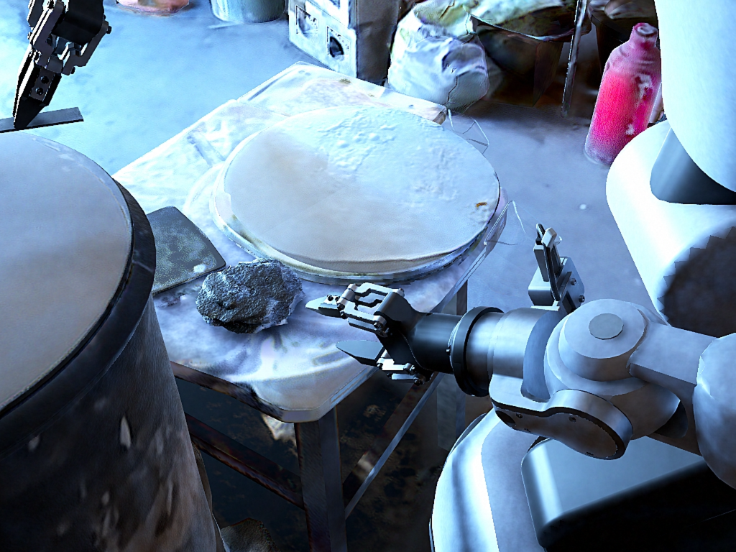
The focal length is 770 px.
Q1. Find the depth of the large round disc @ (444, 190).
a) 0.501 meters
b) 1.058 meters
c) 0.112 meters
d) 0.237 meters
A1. b

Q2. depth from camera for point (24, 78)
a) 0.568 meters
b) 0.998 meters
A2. a

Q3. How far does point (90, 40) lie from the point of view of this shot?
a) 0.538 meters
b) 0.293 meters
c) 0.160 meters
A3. a

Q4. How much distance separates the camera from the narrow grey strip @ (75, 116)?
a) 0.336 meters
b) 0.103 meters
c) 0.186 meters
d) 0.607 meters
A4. d

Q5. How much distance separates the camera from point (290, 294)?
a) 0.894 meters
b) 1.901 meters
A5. a

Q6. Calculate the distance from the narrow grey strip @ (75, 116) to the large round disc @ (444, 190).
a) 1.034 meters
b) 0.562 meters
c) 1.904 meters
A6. b

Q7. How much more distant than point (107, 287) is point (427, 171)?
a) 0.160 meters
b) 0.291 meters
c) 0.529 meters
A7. c

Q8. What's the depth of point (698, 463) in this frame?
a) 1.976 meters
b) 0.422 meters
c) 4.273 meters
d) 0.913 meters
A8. d

